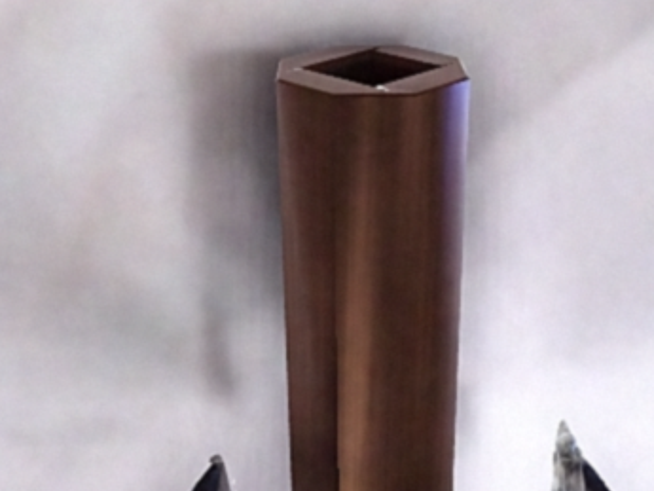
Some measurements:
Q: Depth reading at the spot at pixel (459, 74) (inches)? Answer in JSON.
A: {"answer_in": 4}
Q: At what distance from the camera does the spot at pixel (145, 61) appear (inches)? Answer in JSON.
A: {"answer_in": 5}
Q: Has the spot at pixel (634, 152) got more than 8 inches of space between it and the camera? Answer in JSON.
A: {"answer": false}
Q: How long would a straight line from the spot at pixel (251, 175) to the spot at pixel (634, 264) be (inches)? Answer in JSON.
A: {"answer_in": 2}
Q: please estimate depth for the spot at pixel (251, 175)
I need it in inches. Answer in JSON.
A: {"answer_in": 5}
